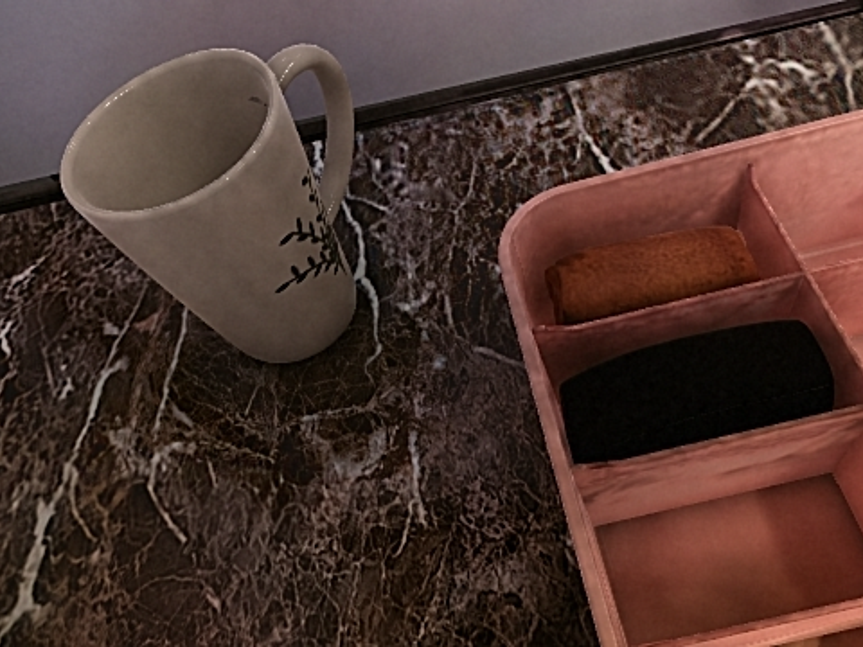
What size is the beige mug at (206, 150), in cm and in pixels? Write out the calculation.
Actual size ≈ 12.4 cm
Edges: (205, 50), (208, 324)
Apparent size = √((208 - 205)² + (324 - 50)²) = 274 px
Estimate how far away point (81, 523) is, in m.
0.348
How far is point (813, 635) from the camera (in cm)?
26.0
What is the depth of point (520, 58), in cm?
52.5
